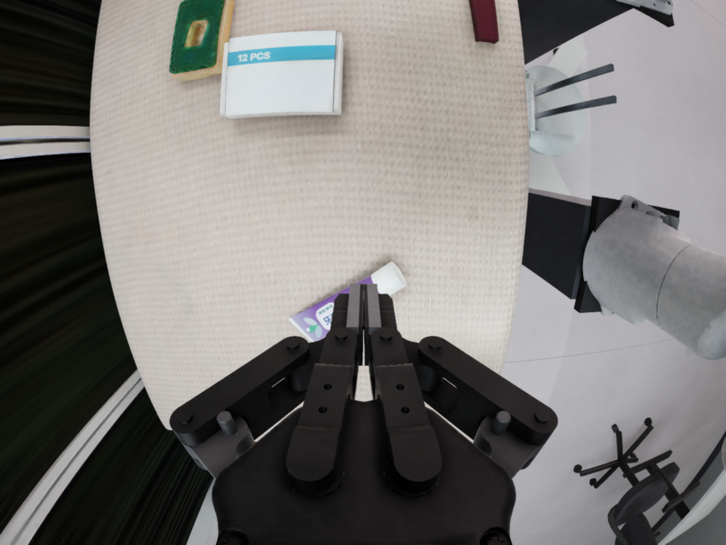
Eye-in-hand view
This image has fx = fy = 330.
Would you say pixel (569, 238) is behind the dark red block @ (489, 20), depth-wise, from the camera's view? yep
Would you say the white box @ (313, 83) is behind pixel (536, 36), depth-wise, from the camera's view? nope
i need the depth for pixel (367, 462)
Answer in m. 0.078m
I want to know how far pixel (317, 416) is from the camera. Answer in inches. 3.4in
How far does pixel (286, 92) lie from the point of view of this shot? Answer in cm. 30.8cm
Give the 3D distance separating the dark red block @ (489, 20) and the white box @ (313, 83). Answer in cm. 22.9cm
